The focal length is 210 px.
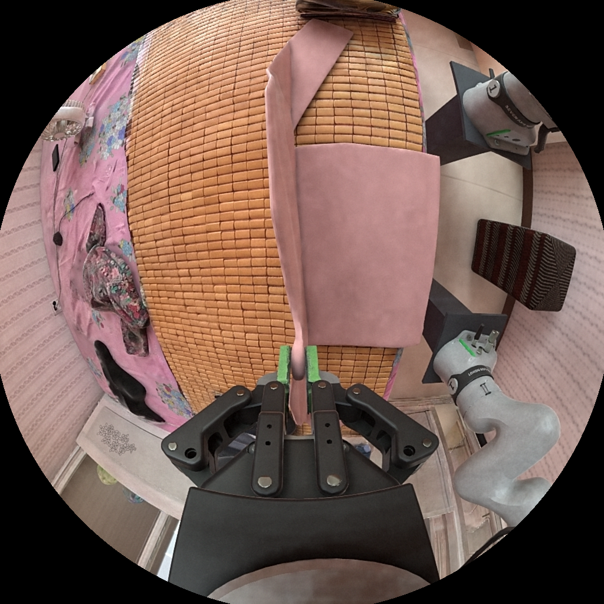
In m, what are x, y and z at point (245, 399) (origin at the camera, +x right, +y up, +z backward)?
(-0.030, -0.052, -0.102)

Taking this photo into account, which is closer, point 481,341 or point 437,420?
point 481,341

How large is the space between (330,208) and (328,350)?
0.338m

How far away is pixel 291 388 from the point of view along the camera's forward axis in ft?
0.580

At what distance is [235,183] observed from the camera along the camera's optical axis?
0.398 metres

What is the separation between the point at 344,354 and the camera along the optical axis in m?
0.529

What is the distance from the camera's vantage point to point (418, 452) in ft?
0.219

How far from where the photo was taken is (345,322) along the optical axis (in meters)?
0.477

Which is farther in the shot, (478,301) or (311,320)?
(478,301)

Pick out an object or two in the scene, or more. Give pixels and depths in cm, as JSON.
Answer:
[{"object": "crumpled black garment", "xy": [123, 389], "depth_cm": 79.5}, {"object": "pink garment", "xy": [361, 285], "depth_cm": 44.1}, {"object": "dark striped box", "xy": [531, 256], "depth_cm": 41.8}, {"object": "dark floral garment", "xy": [118, 298], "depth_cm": 51.3}]

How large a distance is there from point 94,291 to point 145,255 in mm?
284

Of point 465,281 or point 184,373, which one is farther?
point 465,281

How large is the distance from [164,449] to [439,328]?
0.701 m

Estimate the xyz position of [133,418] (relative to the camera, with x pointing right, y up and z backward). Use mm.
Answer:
(-1093, -756, -936)

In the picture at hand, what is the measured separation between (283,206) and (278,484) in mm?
158

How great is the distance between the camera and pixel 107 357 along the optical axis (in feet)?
2.449

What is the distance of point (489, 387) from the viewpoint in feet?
1.014

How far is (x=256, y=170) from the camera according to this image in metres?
0.380
